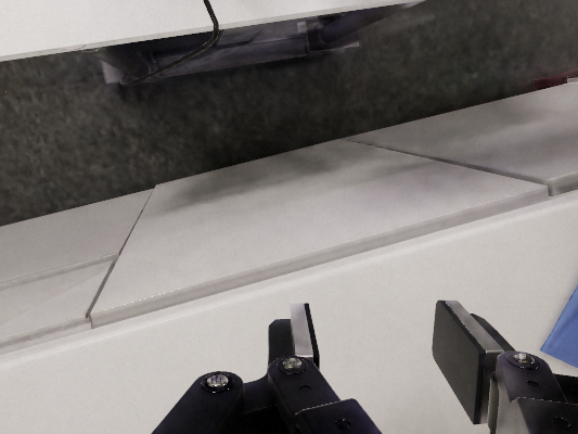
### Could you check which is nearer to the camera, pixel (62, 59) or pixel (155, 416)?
pixel (155, 416)

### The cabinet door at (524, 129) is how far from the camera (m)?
0.749 m

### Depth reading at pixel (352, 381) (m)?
0.411 m

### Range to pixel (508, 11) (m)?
1.295 m

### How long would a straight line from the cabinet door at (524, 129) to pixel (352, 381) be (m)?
0.534 m

